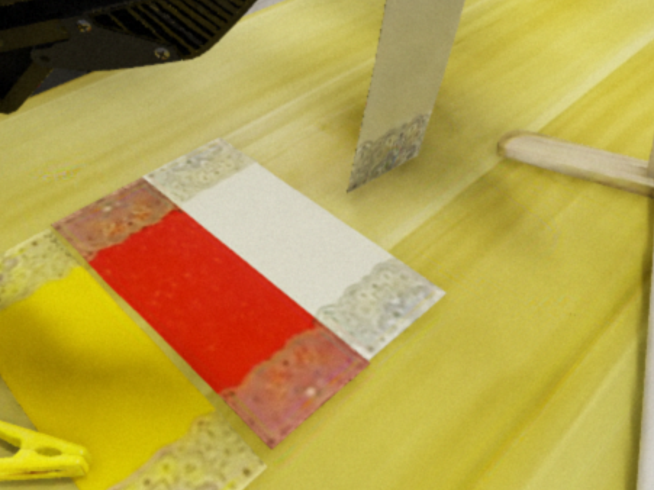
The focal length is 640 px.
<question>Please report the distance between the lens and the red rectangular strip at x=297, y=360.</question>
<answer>Close to 339 millimeters.</answer>
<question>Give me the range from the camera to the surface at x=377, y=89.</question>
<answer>Maybe 368 millimeters.</answer>
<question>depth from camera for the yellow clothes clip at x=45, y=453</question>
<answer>The depth is 292 millimeters.</answer>
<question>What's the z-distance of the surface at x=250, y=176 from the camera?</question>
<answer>Close to 441 millimeters.</answer>
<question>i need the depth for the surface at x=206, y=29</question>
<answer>About 191 millimeters.</answer>
